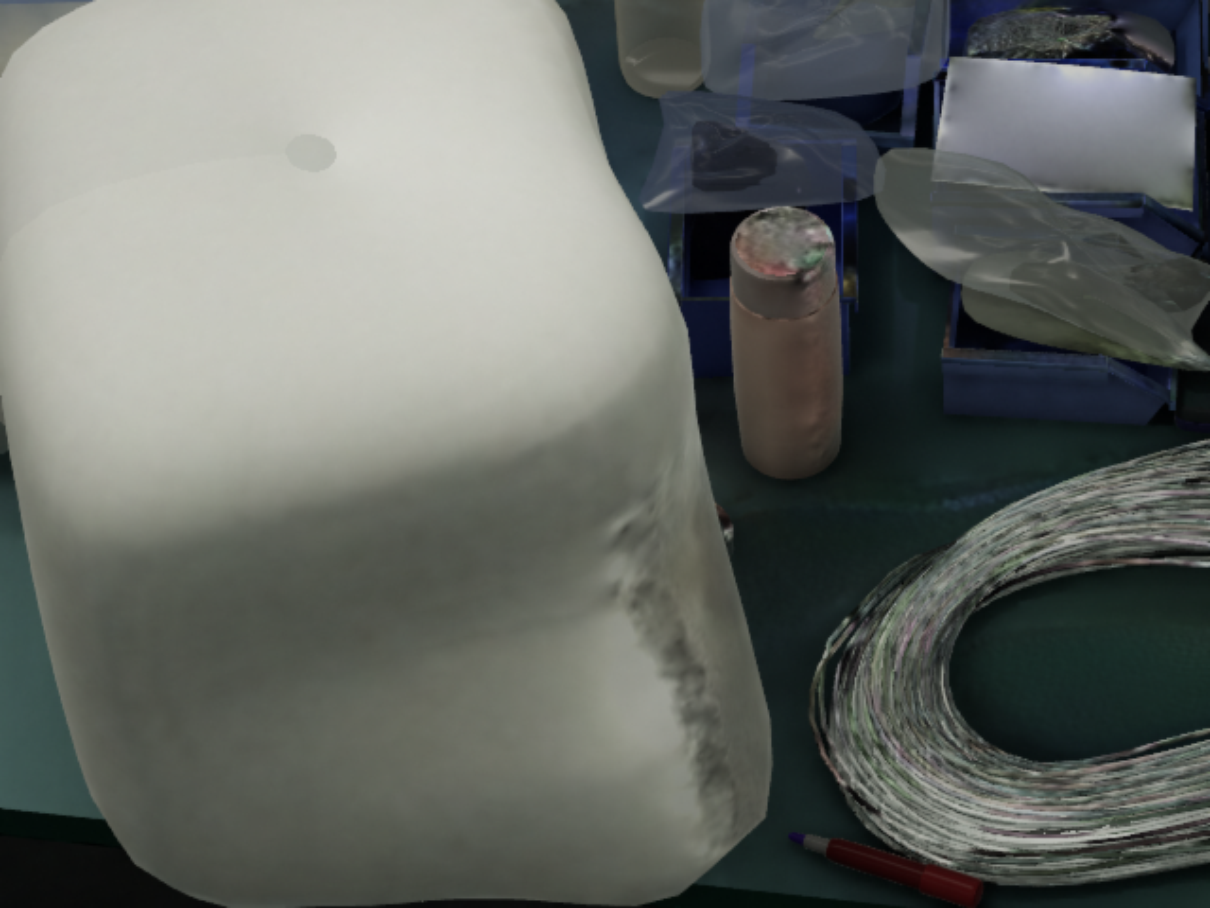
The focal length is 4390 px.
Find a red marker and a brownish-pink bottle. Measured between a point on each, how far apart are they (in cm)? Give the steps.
Red marker: at (912, 876), depth ≈ 265.5 cm
Brownish-pink bottle: at (791, 441), depth ≈ 285.1 cm
Gap across the image ≈ 27.1 cm
Depth gap = 285.1 - 265.5 = 19.6 cm
Distance = sqrt(gap across the image^2 + depth gap^2) = sqrt(27.1^2 + 19.6^2) = 33.4 cm
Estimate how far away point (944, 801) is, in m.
2.67
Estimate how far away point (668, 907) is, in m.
2.71
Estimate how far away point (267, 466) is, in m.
2.38
